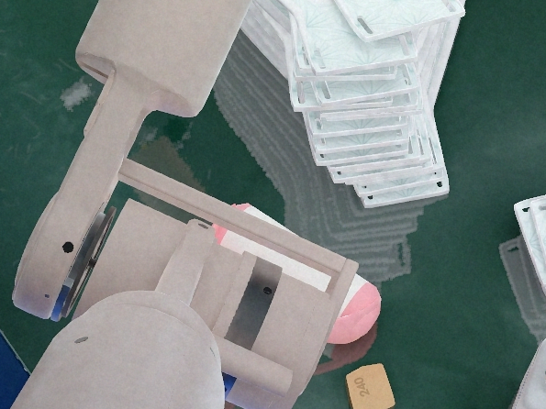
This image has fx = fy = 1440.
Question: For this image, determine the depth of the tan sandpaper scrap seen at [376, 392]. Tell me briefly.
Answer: It's 1004 mm away.

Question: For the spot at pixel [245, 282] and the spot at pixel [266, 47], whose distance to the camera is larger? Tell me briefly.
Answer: Looks like the spot at pixel [266, 47].

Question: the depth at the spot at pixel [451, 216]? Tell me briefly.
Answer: Maybe 1069 mm.

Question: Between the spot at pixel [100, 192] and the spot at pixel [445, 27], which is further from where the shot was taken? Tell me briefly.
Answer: Probably the spot at pixel [445, 27].

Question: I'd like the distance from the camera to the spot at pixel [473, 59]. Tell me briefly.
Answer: 1126 mm.

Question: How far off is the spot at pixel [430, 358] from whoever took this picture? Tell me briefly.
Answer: Somewhere near 1022 mm.

